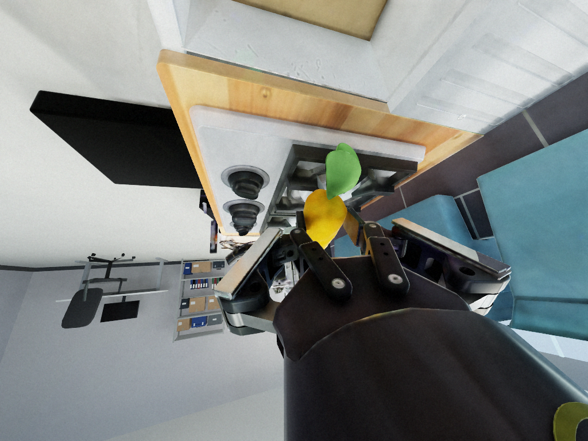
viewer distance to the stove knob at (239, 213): 24.1 centimetres
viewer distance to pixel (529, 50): 10.8 centimetres
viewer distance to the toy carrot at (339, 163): 12.2 centimetres
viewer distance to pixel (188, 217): 182.3 centimetres
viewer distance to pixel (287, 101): 12.4 centimetres
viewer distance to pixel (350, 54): 15.1 centimetres
